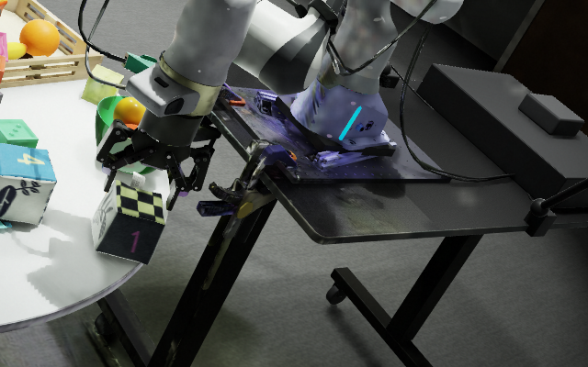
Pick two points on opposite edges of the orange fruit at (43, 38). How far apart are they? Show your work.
Real size ~ 7.1 cm
Endpoints: (19, 38), (59, 38)
Size in pixels = 59 - 19 = 40 px
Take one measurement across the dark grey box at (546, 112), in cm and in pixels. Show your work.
Real size ~ 16.4 cm
Endpoints: (525, 95), (575, 134)
Size in pixels = sqrt((575 - 525)**2 + (134 - 95)**2) = 63 px
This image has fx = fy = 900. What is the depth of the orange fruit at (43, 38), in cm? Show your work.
Distance from the camera = focal length * real size / size in pixels = 900 * 7.1 / 40 = 159.8 cm
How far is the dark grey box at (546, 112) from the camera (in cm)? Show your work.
Distance from the camera = focal length * real size / size in pixels = 900 * 16.4 / 63 = 234.3 cm
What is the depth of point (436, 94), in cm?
225.6
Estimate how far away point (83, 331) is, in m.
2.23
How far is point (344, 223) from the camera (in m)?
1.57
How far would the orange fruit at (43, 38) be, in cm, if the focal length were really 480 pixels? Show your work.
Distance from the camera = focal length * real size / size in pixels = 480 * 7.1 / 40 = 85.2 cm
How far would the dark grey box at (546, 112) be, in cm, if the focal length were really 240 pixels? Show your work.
Distance from the camera = focal length * real size / size in pixels = 240 * 16.4 / 63 = 62.5 cm
